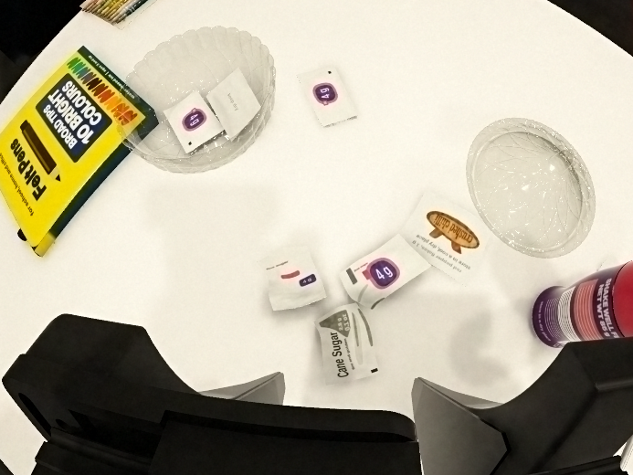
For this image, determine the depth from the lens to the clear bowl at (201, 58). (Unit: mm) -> Looks like 286 mm.
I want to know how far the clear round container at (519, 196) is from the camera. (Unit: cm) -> That's 24.5 cm.
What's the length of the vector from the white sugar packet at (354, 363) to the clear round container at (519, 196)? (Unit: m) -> It comes to 0.168 m.
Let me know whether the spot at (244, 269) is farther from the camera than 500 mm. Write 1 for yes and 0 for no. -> 0
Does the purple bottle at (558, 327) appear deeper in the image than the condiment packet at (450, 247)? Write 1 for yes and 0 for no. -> 0
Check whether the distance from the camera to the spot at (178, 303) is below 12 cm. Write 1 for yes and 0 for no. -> 0
